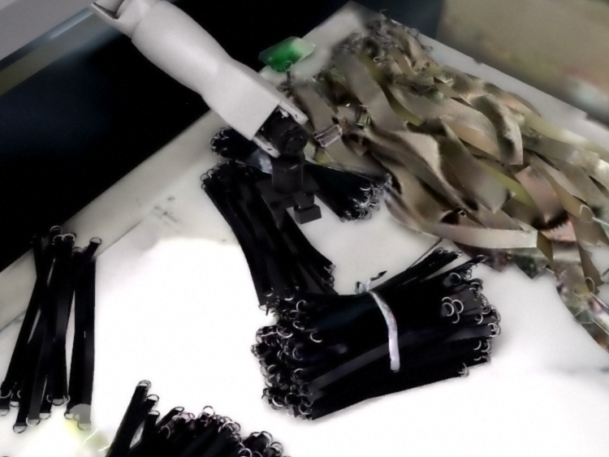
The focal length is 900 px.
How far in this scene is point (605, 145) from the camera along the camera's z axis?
6.455 feet

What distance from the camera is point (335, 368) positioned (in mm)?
1490

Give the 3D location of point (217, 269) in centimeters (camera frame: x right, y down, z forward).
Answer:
(-16.5, 7.7, 169.9)

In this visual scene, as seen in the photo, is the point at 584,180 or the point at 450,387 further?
the point at 584,180

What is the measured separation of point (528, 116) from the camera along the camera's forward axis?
6.466 feet

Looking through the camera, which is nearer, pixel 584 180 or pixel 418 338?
pixel 418 338

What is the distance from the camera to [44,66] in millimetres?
3178

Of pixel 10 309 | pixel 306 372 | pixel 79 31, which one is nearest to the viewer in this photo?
pixel 306 372

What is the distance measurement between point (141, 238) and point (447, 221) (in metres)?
0.59

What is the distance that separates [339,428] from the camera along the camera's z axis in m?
1.50

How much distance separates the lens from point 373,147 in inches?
73.30

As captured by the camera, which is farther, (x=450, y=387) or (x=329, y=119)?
(x=329, y=119)

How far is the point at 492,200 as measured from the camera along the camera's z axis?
5.662ft

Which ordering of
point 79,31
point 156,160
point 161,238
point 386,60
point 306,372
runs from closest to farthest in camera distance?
point 306,372 < point 161,238 < point 156,160 < point 386,60 < point 79,31

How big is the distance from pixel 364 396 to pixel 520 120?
2.446 feet

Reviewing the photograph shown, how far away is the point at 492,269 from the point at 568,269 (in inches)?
5.57

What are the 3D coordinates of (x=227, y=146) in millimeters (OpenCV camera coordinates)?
(-160, -171, 1872)

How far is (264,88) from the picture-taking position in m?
1.55

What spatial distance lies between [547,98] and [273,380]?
3.217 feet

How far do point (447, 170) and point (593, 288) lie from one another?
0.36 meters

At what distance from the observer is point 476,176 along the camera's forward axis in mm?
1773

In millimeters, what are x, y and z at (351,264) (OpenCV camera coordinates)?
(89, 68, 1721)

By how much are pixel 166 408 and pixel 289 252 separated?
1.267 feet
